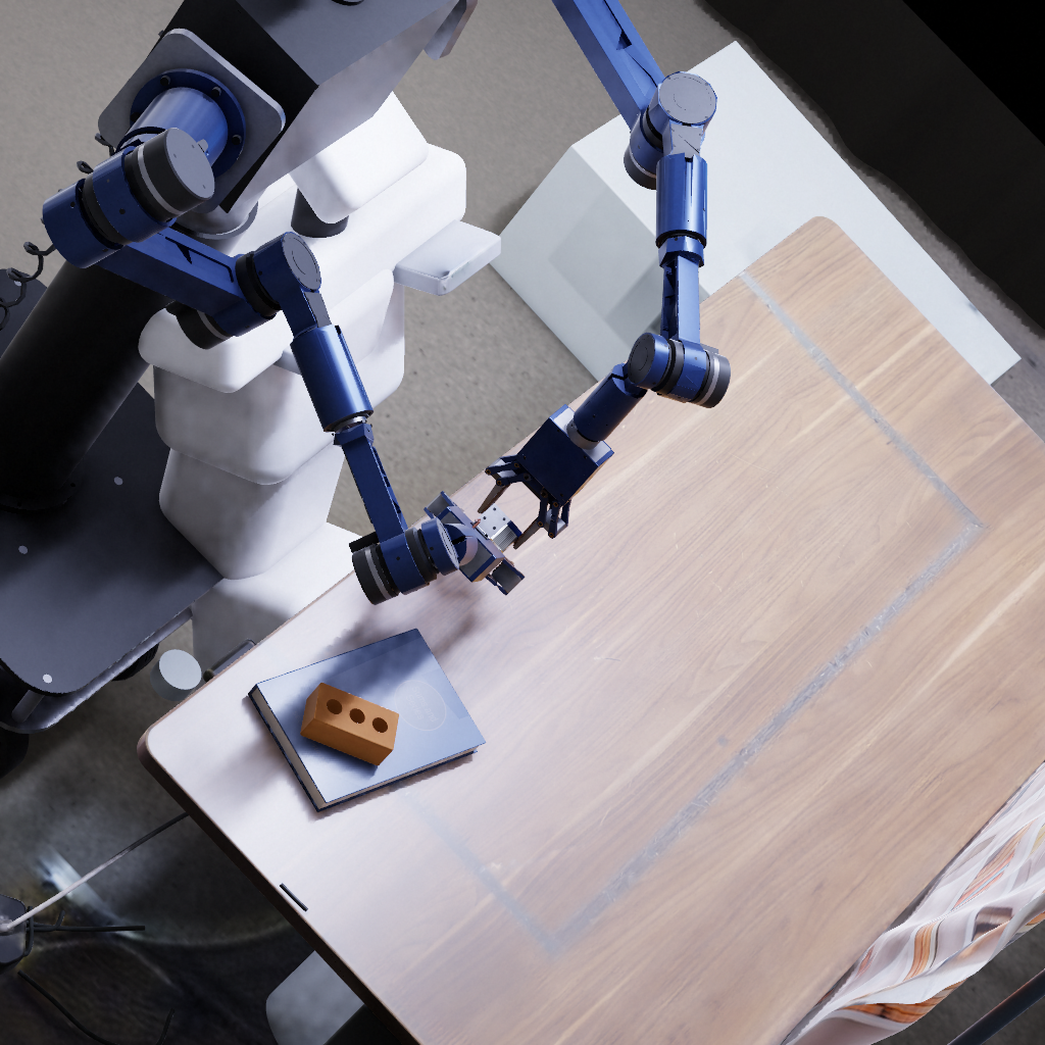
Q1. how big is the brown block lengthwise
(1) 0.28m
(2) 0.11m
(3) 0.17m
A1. 2

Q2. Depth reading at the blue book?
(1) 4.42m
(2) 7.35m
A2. 1

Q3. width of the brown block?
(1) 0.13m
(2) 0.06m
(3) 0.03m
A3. 2

